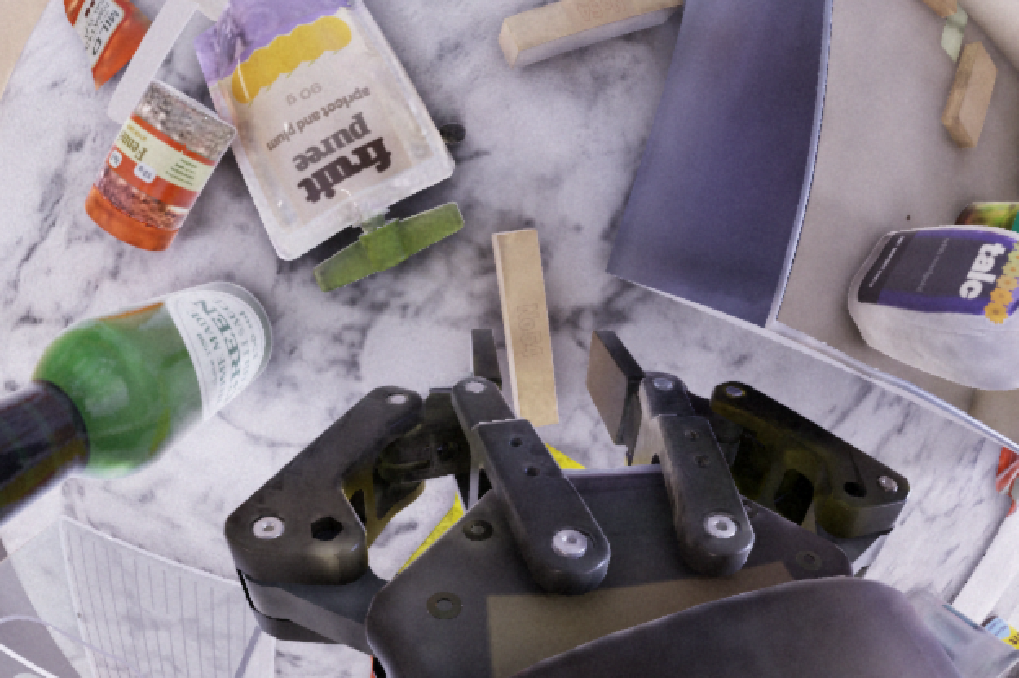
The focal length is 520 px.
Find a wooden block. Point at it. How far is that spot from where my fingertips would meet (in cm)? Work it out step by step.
Where the fingertips would meet: pixel (539, 355), depth ≈ 17.0 cm
Wooden block: pixel (519, 292), depth ≈ 18.9 cm
Ahead = object depth − fingertip depth = 18.9 − 17.0 = 1.9 cm
Right of the fingertips ≈ -0.4 cm
Down from the fingertips ≈ -2.1 cm
Straight-line distance = √(ahead² + right² + down²) = √(1.9² + (-0.4)² + (-2.1)²) = 2.9 cm
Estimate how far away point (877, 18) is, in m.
0.189
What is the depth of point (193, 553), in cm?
23.5
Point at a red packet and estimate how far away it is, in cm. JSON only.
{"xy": [110, 22], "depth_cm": 18.4}
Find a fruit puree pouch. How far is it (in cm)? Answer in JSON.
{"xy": [318, 69], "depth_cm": 17.6}
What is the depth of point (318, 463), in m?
0.093
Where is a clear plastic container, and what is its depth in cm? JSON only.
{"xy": [36, 647], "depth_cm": 19.4}
